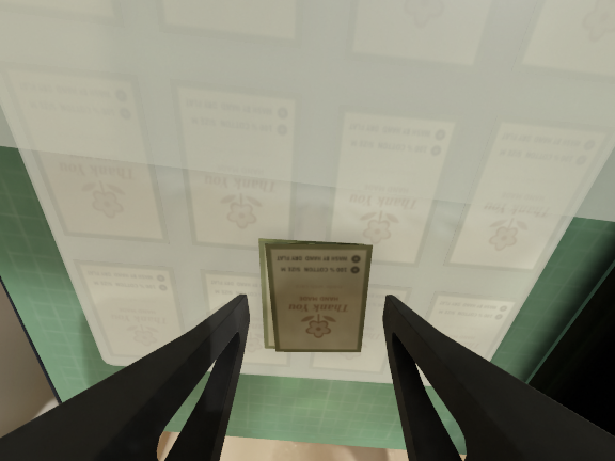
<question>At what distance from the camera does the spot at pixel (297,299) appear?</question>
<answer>around 0.13 metres</answer>
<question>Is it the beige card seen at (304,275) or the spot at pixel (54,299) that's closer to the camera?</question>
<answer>the beige card seen at (304,275)</answer>
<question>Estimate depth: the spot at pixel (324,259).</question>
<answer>around 0.12 metres</answer>
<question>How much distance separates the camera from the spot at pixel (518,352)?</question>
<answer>around 0.15 metres</answer>
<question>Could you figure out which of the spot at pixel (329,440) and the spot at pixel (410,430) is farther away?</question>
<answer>the spot at pixel (329,440)</answer>
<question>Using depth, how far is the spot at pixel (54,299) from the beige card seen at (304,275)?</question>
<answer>around 0.13 metres</answer>
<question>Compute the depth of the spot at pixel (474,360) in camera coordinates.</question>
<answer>around 0.06 metres</answer>
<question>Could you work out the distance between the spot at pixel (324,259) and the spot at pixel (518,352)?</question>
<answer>around 0.13 metres</answer>
